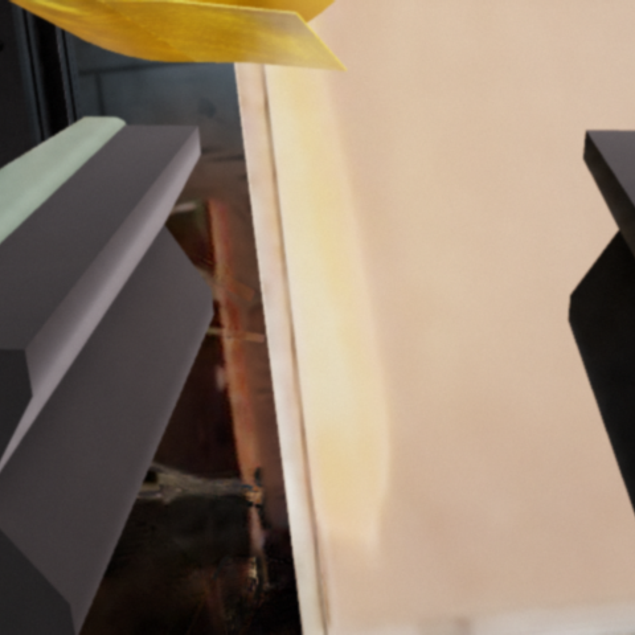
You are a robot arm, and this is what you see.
the spot at pixel column 507, row 117 offset from gripper (L/R) (centimeters; use signs: + is right): +2.8
the spot at pixel column 502, row 225 left-right relation to gripper: right
Up/down (gripper camera) from the tool axis to the spot at pixel column 502, row 225: down
